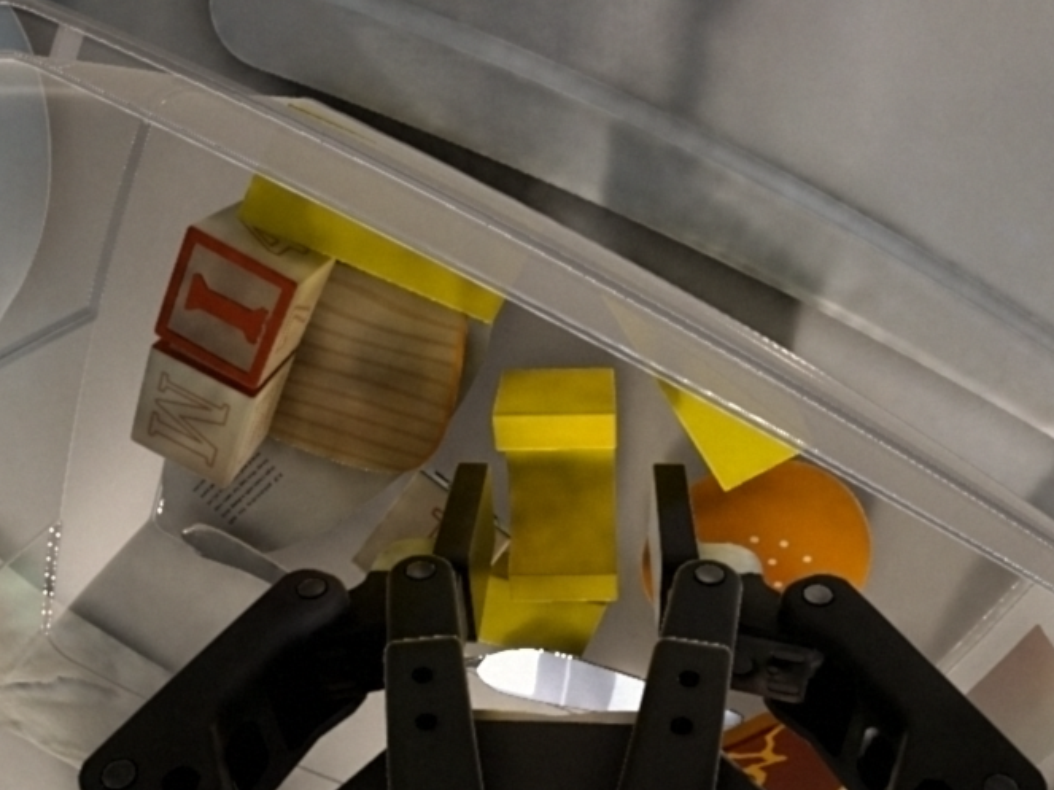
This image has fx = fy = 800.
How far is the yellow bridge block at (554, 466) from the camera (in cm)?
22.2
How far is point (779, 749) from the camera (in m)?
0.270
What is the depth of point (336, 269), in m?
0.193
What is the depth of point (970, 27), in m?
0.166
